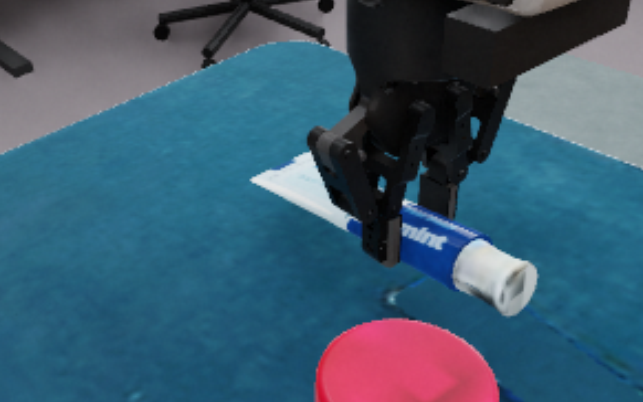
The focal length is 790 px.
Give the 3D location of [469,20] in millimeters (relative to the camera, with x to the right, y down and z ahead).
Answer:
(57, -72, 330)

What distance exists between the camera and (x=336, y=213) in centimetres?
50.5

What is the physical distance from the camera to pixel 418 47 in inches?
14.89

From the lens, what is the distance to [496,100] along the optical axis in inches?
18.24

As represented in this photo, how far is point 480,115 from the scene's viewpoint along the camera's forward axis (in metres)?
0.471

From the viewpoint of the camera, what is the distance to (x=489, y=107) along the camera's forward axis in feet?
1.531

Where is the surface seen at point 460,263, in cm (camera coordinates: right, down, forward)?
(7.3, 3.4, 44.4)

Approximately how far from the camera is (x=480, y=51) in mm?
330

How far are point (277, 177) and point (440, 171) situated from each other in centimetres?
12.6

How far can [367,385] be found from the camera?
0.466 ft

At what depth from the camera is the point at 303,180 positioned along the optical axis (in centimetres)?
54.3

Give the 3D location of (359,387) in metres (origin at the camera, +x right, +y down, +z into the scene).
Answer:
(0.006, 0.033, 0.142)

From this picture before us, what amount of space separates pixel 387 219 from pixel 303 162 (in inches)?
5.47

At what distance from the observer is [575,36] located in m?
0.359

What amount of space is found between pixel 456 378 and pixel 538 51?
0.231 m
